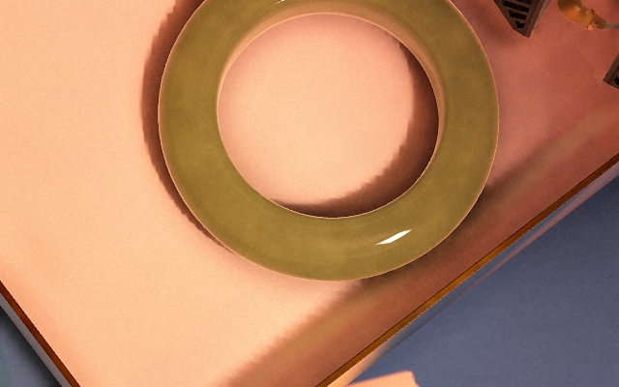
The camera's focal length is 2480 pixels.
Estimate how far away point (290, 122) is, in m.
0.62
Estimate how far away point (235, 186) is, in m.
0.59
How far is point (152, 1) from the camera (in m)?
0.62
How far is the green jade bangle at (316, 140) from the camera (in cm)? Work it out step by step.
Physical span ~ 8.2 cm
Edge pixels: (160, 140), (496, 140)
Span in pixels = 496 - 160 = 336 px
Depth = focal length * physical span / span in pixels = 2480 * 8.2 / 336 = 60.5 cm
